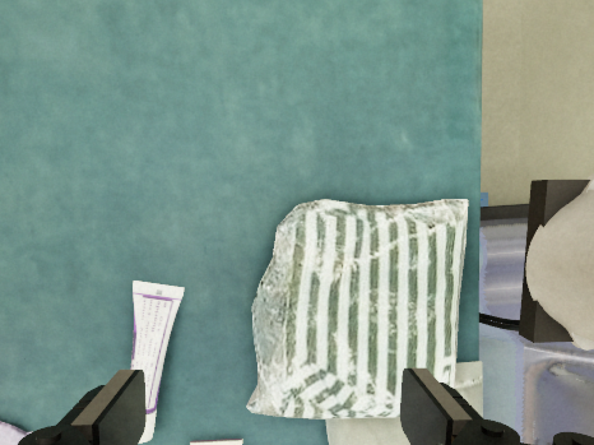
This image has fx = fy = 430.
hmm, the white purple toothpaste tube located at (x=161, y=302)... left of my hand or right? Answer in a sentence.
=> To bring the tool in line with the white purple toothpaste tube located at (x=161, y=302), nudge it left.
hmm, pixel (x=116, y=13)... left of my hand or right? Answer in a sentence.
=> To bring the tool in line with pixel (x=116, y=13), nudge it left.
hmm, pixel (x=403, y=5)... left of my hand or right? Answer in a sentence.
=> To bring the tool in line with pixel (x=403, y=5), nudge it right.
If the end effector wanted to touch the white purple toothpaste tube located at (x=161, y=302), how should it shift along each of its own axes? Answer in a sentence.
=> In the end effector's own frame, reaching the white purple toothpaste tube located at (x=161, y=302) takes a move of 4.6 inches to the left, 1.7 inches down and 11.8 inches forward.
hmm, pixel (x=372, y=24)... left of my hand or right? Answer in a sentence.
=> To bring the tool in line with pixel (x=372, y=24), nudge it right.
